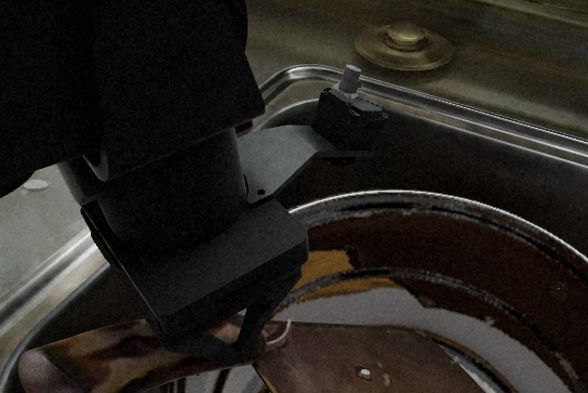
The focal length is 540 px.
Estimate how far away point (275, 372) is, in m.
0.317
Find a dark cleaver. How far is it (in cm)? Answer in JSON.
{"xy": [346, 379], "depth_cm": 35.0}
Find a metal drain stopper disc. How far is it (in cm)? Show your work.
Position in the image: (397, 43)
Edge pixels: (355, 47), (452, 47)
Size in pixels = 452 - 355 = 97 px
Actual size: about 8.4 cm
Distance from the camera = focal length * actual size / size in pixels = 540 * 8.4 / 97 = 46.8 cm
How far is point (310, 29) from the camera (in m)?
0.493
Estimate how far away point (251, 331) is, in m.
0.271
